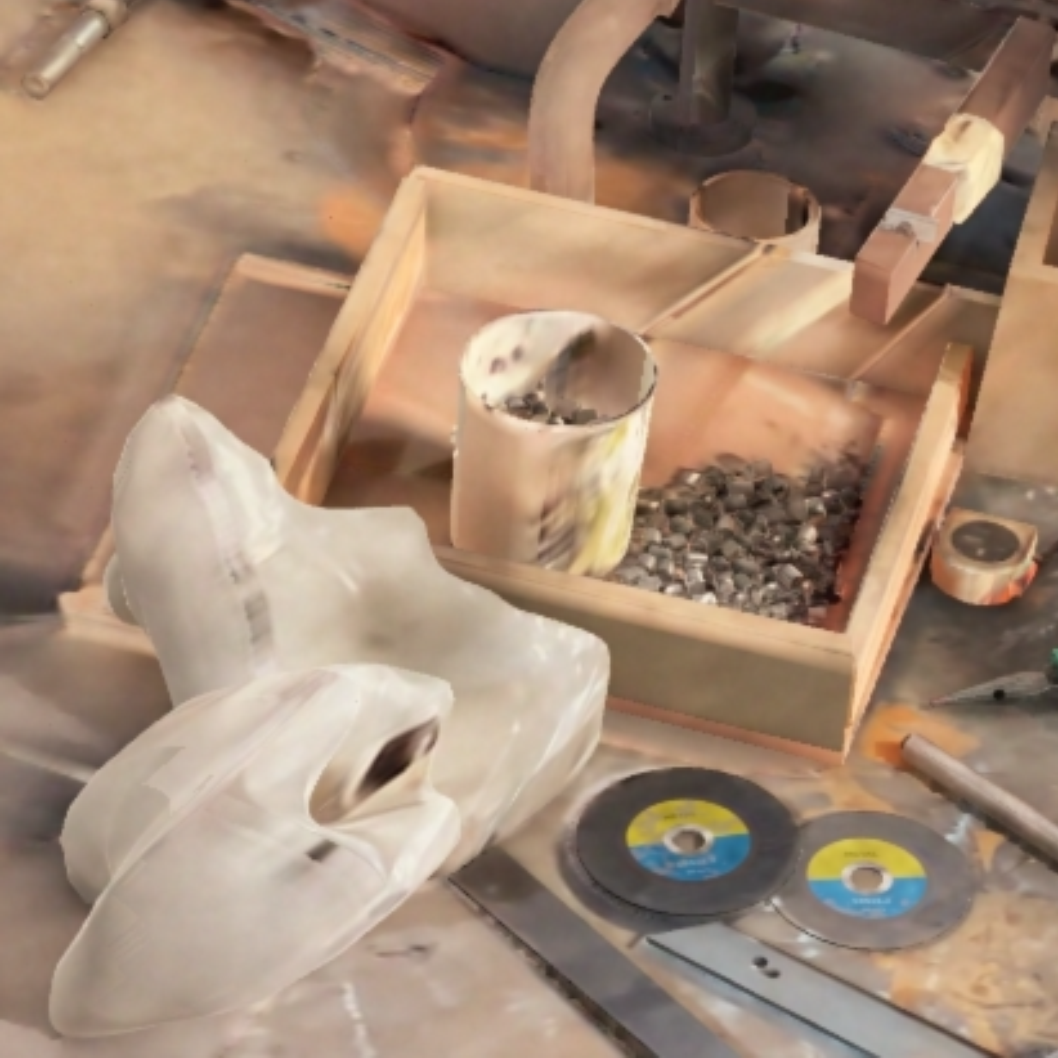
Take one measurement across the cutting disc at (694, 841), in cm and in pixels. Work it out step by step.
Physical span ≈ 10.7 cm
Edges: (576, 841), (800, 841)
Span in the image = 800 - 576 = 224 px
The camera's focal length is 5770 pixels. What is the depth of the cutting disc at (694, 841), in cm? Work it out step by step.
Distance = focal length × physical span / span in the image = 5770 × 10.7 / 224 = 275.6 cm
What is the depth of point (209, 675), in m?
2.742
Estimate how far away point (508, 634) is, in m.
2.756
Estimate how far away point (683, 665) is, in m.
2.803
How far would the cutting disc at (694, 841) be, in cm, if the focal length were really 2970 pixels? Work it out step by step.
Distance = focal length × physical span / span in the image = 2970 × 10.7 / 224 = 141.9 cm
